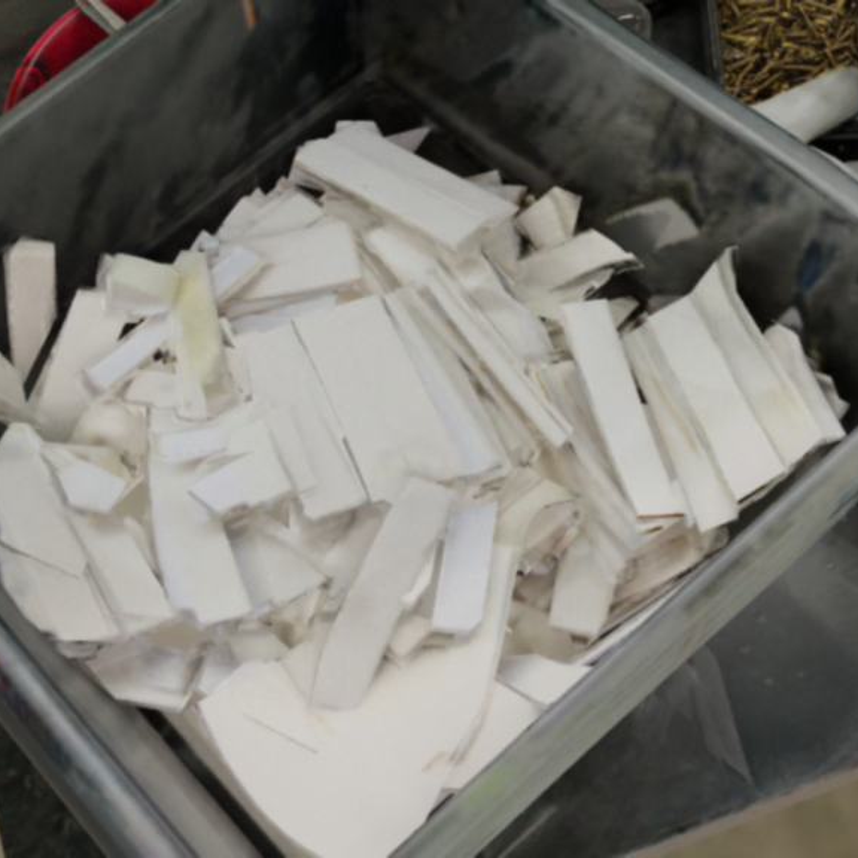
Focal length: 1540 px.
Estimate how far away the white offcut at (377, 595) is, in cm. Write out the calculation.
Physical size: about 10.4 cm
Edge pixels: (324, 713), (429, 482)
Size in the image = sqrt((429 - 324)^2 + (713 - 482)^2) = 254 px
Depth = focal length * physical size / size in the image = 1540 * 10.4 / 254 = 63.1 cm
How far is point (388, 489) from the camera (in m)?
0.645
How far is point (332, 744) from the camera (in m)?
0.608
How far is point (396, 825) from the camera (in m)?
0.574
